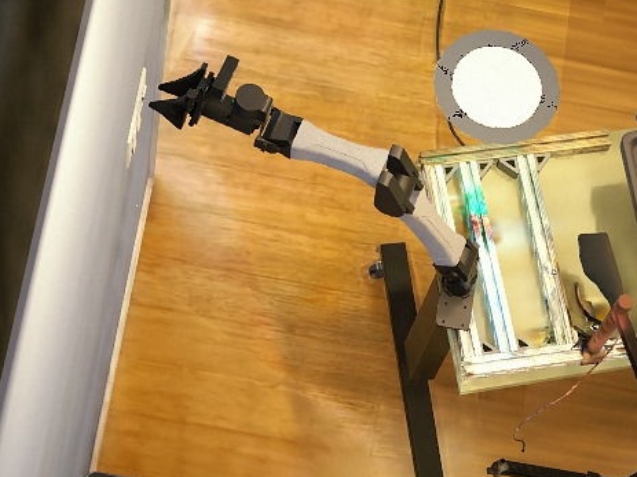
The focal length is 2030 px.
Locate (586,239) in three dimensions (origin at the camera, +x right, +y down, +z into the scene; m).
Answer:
(0.554, 0.003, 4.193)

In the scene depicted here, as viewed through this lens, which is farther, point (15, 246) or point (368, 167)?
point (368, 167)

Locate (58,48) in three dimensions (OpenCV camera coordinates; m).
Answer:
(-0.411, -0.300, 3.207)

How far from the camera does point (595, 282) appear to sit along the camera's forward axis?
13.598 feet

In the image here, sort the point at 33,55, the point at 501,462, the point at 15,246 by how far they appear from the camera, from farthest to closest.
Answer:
1. the point at 501,462
2. the point at 15,246
3. the point at 33,55

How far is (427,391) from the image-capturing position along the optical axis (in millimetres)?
4824

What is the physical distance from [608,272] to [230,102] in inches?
33.90

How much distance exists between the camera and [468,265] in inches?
161.22

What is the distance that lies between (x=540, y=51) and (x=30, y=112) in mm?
894

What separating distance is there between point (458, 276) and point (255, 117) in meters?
0.560

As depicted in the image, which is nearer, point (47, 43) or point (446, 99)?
point (446, 99)

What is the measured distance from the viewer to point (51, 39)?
3073 mm

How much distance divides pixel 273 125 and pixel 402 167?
26.0 cm

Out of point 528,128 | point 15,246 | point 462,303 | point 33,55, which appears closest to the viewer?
point 528,128

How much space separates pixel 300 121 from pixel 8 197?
1105 mm

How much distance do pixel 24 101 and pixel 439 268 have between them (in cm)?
144.2

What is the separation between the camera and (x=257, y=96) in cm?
383.4

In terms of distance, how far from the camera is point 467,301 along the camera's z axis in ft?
13.787

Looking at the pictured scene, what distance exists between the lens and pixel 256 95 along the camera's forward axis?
12.579ft

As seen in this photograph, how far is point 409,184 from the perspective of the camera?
3.922 m

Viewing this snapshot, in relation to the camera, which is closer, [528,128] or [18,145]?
[528,128]

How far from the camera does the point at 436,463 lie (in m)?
4.757

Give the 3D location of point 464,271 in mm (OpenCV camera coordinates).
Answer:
(293, 66, 4084)
